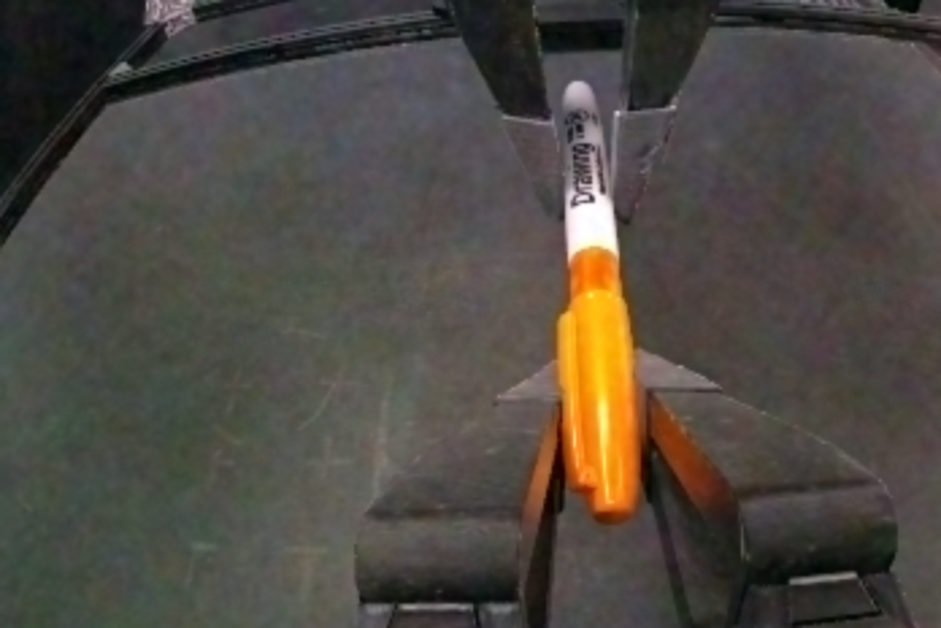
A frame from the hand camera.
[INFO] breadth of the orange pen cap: 14 millimetres
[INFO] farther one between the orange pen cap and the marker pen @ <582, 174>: The marker pen
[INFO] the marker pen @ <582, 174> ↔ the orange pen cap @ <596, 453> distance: 82 millimetres
